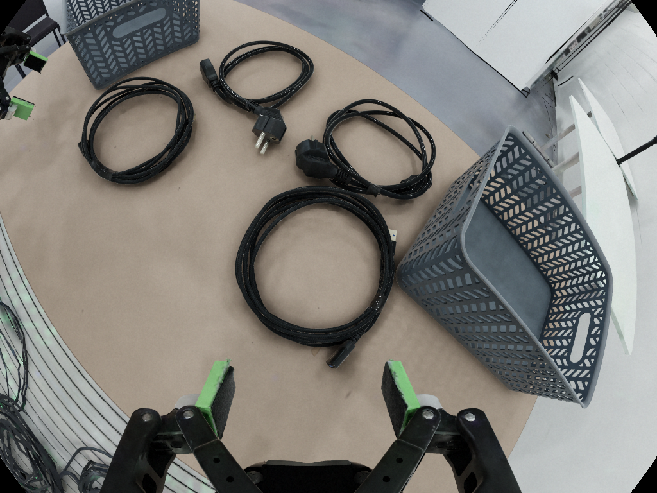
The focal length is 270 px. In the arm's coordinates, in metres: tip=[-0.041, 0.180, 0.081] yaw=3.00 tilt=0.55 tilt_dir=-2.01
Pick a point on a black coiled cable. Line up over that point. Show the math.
Black coiled cable: pixel (251, 299)
Spot straight below the gripper: (289, 346)
Error right in the picture ≈ -0.038 m
Error up in the picture ≈ 0.045 m
Picture right, in the arm's axes = (cos(yaw), sin(yaw)) = (cos(3.00), sin(3.00)) = (-0.990, 0.141)
Picture up, in the arm's axes = (-sin(yaw), cos(yaw)) = (-0.141, -0.990)
Move = error right * picture right + error up * picture up = -0.038 * (-0.990, 0.141) + 0.045 * (-0.141, -0.990) = (0.031, -0.050) m
Target = tip + move = (-0.041, 0.180) + (0.031, -0.050) = (-0.010, 0.130) m
Distance to move = sqrt(0.031^2 + (-0.050)^2) = 0.059 m
Lined up before moving (within 0.02 m)? 0.059 >= 0.02, so no
